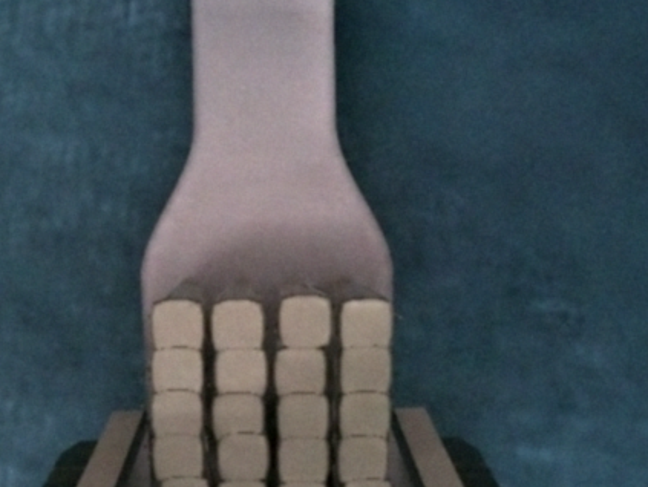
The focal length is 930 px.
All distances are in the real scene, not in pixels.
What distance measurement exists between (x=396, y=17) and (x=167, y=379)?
0.257 ft

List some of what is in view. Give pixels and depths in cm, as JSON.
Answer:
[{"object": "light grey brush", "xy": [233, 270], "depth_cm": 13.6}]

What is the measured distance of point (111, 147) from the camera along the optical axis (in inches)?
6.33

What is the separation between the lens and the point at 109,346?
0.166 m

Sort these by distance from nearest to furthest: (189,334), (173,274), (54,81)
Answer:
(189,334), (173,274), (54,81)

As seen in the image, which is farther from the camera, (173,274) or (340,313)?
(173,274)

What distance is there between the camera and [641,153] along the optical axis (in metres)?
0.166

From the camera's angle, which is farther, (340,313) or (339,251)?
(339,251)

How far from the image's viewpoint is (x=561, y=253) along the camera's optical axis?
6.59 inches

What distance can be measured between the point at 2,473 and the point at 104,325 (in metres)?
0.035

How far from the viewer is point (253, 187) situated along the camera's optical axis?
5.27 inches

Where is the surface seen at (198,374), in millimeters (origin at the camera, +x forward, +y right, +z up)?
(114, -16, -16)

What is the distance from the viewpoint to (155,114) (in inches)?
6.32

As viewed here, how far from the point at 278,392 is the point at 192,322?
14 mm

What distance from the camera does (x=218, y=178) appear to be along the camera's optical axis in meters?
0.134

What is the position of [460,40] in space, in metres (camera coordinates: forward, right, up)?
(0.161, 0.023, 0.034)

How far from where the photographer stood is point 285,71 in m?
0.138
